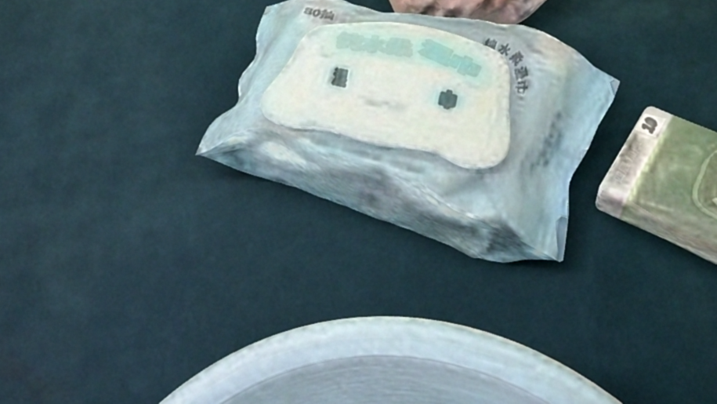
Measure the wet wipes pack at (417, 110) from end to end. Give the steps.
Actual span ≈ 17.8 cm
Edges: (256, 51), (575, 169)
Apparent span = √((575 − 256)² + (169 − 51)²) = 340 px
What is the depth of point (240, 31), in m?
0.47
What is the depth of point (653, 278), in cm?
35.4
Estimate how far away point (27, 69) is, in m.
0.49
